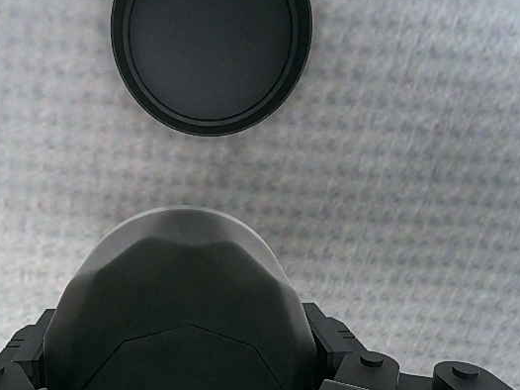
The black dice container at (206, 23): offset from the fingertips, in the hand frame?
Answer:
0.013m to the right; 0.110m up; 0.077m forward.
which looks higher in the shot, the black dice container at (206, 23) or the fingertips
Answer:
The black dice container at (206, 23).
